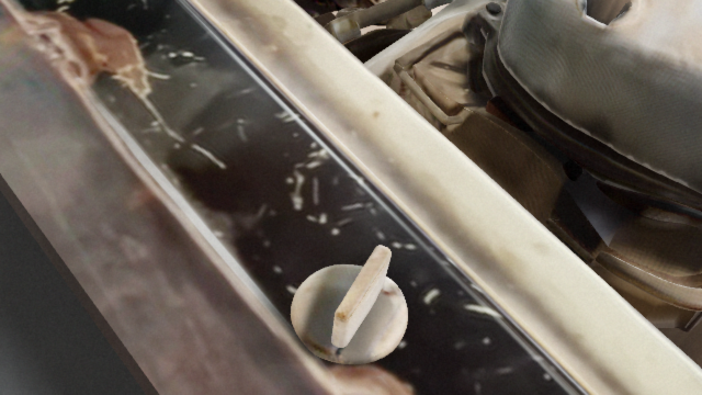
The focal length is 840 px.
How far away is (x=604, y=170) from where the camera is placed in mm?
415

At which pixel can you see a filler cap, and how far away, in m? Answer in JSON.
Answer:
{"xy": [370, 326], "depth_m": 0.209}

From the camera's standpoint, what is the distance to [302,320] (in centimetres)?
20.9

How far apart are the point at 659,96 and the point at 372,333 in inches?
9.03

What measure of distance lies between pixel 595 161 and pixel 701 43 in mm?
78

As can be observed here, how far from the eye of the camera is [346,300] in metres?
0.191

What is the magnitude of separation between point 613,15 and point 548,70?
3.9cm

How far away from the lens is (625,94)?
1.265ft

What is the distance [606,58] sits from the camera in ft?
1.249

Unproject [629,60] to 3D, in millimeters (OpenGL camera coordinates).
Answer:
(124, 61, -374)

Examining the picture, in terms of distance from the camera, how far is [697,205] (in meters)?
0.404

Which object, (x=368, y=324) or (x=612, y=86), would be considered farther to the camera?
(x=612, y=86)

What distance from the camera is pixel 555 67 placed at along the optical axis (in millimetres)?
404

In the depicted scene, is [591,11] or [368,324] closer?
[368,324]

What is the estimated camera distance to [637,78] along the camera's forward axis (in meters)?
0.376

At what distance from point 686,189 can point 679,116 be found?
0.048 m

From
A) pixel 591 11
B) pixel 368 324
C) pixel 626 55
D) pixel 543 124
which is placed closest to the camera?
pixel 368 324

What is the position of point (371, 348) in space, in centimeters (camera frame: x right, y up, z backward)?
(0.5, -3.7, -20.5)
